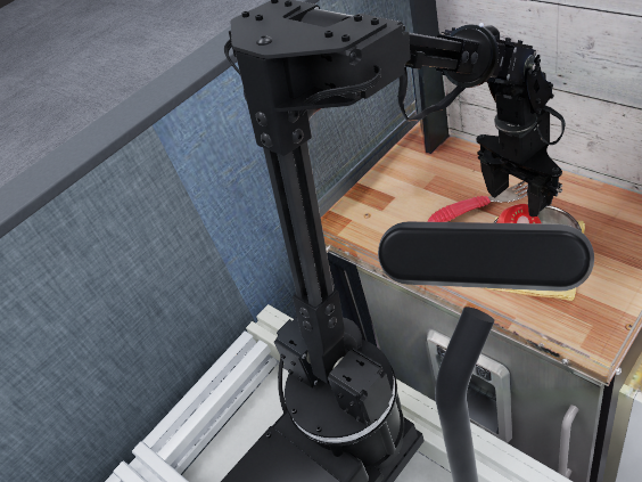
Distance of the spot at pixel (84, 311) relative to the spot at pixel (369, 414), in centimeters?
36.6 centimeters
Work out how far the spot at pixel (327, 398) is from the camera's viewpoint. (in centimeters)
52.2 centimeters
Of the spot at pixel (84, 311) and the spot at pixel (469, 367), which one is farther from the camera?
The spot at pixel (84, 311)
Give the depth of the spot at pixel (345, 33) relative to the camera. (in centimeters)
32.8 centimeters
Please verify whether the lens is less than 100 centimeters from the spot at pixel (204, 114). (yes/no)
Yes
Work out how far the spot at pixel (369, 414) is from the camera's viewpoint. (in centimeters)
48.1 centimeters
